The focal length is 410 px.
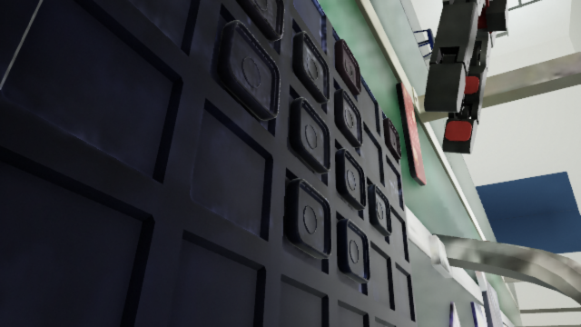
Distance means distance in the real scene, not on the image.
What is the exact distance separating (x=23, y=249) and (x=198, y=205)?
66 mm

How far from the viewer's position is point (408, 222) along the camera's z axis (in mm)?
559

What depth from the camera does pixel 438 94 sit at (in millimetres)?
488

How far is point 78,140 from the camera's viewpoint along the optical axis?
123 mm

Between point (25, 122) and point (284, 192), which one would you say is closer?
point (25, 122)

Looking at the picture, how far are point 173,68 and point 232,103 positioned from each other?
40 mm

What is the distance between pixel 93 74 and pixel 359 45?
18.20 inches

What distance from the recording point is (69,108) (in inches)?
4.98

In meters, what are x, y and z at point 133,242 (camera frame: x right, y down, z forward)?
(-0.053, 0.027, 0.138)

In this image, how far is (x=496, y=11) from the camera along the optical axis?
556 mm

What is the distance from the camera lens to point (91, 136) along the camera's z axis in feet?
0.431

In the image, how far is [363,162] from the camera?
38.0 cm

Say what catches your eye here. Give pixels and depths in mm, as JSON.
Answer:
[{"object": "watch housing", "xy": [355, 181], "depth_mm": 343}]

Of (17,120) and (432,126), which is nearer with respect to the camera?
(17,120)

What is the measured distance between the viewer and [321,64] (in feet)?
1.070

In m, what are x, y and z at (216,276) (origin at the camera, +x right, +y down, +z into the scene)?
(-0.031, 0.047, 0.171)
